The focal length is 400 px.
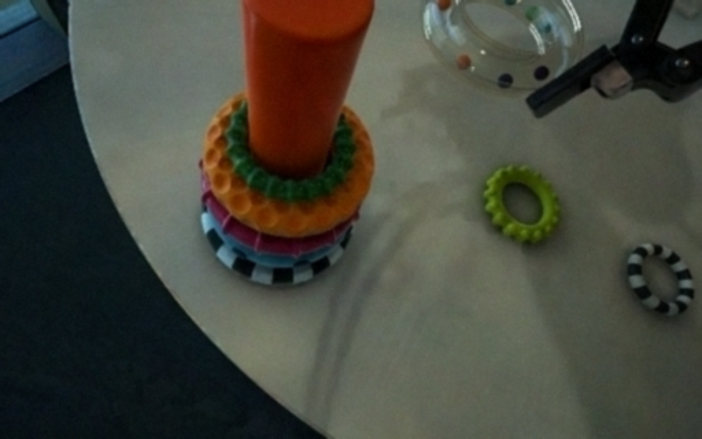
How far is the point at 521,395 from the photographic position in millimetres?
285

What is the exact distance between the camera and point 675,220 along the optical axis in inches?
14.71

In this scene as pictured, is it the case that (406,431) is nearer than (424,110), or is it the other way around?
(406,431)

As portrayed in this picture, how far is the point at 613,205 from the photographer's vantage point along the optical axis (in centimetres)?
36.4

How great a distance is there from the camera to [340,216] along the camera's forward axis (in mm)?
198

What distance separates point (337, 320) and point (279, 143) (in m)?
0.152

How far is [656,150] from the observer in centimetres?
40.1

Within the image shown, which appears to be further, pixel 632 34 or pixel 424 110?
pixel 424 110

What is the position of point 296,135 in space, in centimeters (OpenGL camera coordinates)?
(-2.1, 3.3, -15.7)

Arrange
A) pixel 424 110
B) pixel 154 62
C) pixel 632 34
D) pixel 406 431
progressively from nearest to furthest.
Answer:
pixel 632 34 < pixel 406 431 < pixel 154 62 < pixel 424 110

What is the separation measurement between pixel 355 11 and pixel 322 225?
10.2 centimetres

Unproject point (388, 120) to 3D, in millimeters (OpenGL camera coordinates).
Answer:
(33, 86, -345)

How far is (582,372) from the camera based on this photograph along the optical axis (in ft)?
0.987

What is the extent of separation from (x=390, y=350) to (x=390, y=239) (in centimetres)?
8.1

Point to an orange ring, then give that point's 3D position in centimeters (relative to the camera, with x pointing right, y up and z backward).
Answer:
(321, 216), at (-1.4, 0.2, -19.4)

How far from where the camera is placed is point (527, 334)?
0.302 metres

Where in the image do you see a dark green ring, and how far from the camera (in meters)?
(252, 174), 0.181 meters

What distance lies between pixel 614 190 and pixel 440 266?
19.8cm

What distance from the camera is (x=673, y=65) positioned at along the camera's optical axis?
6.14 inches
